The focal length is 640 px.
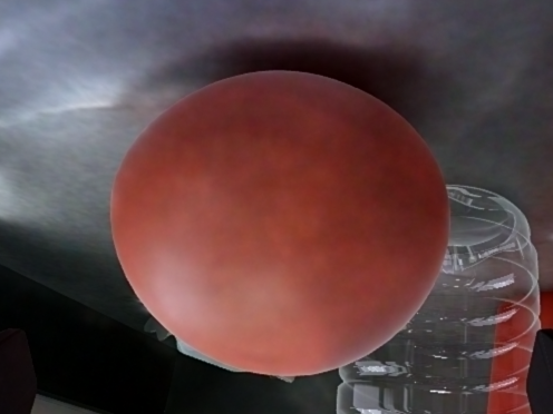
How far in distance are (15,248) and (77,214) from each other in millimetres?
64

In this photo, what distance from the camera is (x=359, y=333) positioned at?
5.44 inches

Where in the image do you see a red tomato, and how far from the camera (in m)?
[252,225], 0.124 m

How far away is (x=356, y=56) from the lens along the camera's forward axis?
0.15 metres

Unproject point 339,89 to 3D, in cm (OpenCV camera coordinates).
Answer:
(1.4, -2.6, 13.9)

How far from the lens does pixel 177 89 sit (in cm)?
17.6

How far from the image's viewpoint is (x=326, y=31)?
0.15 m

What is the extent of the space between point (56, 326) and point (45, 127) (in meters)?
0.18

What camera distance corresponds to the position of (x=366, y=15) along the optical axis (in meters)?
0.14

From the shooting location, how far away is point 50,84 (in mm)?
183

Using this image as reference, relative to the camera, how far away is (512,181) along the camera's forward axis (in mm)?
191

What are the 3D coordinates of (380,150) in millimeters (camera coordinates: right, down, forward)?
(22, -12, 130)

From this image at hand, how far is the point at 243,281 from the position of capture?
0.419ft

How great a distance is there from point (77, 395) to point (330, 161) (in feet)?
0.94
